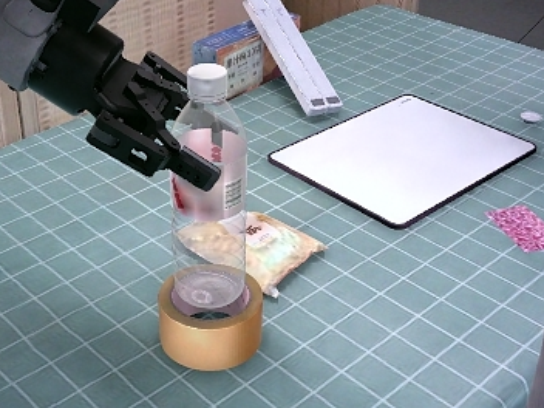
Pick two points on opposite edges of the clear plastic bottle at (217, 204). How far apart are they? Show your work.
Physical span ≈ 6.2 cm
Edges: (171, 204), (245, 204)
Apparent span = 245 − 171 = 74 px
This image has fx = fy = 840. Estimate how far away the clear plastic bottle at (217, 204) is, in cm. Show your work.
Distance = focal length × physical span ÷ apparent span = 840 × 6.2 ÷ 74 = 70.4 cm
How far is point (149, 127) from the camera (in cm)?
65.6
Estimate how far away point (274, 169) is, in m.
1.081
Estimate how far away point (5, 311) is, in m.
0.835
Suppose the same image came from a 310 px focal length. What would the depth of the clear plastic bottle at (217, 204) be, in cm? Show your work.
Distance = focal length × physical span ÷ apparent span = 310 × 6.2 ÷ 74 = 26.0 cm
